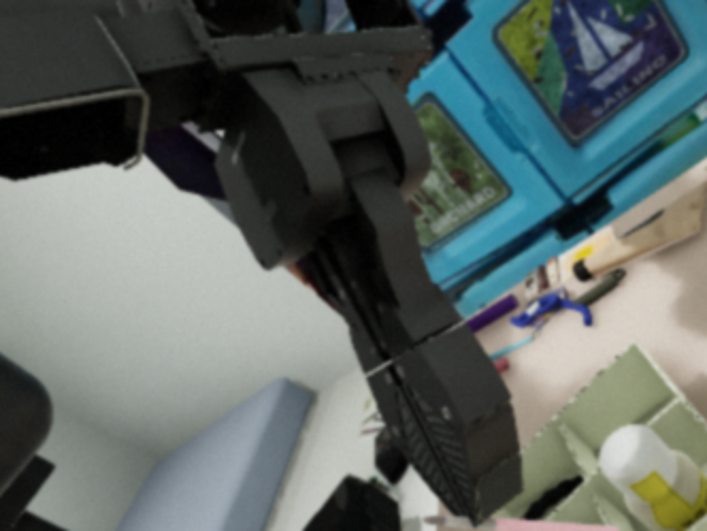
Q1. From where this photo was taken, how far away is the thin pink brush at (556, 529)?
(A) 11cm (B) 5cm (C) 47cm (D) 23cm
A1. D

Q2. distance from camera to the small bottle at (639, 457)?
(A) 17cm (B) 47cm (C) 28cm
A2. C

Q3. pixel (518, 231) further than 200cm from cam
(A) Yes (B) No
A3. B

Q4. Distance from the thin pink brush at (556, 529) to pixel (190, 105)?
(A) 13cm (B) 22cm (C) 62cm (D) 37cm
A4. B

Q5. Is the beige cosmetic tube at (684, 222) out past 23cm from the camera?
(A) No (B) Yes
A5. B

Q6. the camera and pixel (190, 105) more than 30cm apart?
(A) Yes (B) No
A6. B

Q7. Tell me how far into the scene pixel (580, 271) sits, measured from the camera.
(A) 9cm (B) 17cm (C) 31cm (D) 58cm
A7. D

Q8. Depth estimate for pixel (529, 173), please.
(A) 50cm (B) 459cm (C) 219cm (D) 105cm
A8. D

